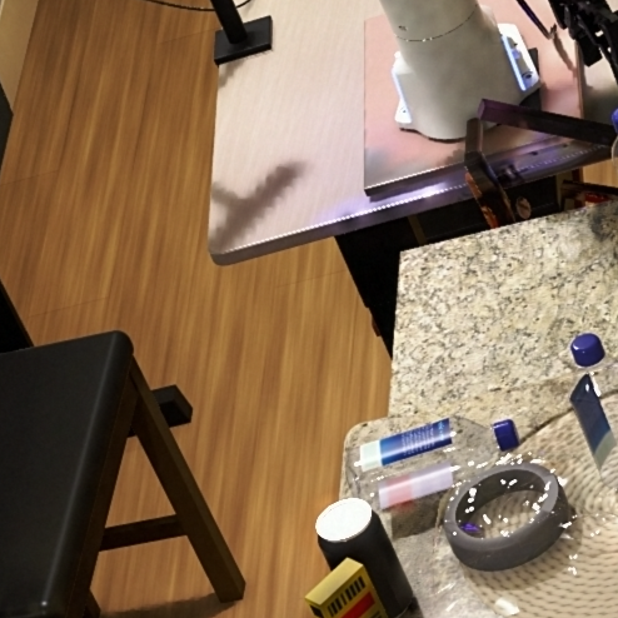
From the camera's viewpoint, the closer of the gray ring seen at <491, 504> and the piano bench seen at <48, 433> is the gray ring.
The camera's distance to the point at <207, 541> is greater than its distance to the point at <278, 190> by 0.73 m.
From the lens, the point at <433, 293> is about 4.10 m away.
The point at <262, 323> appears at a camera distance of 5.70 m.
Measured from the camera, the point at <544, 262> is 4.07 m away.
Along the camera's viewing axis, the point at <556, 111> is 4.26 m out.
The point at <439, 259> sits 4.15 m from the camera.
